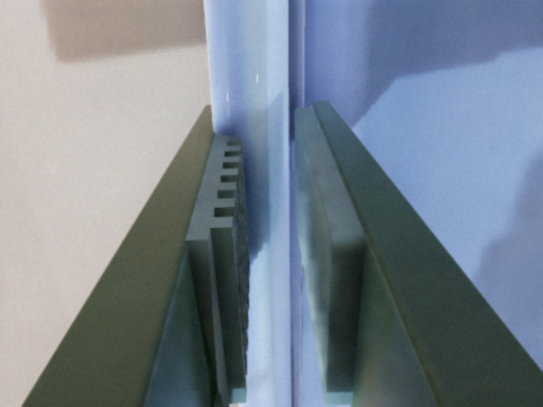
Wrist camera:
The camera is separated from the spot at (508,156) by 12 centimeters.
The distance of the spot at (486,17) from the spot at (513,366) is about 10 centimeters.
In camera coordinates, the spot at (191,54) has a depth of 12 centimeters.
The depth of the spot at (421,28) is 10 centimeters.
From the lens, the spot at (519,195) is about 13 centimeters away.
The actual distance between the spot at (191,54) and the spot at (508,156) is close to 9 centimeters.
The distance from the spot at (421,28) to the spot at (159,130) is 7 centimeters.
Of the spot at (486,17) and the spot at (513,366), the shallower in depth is the spot at (513,366).
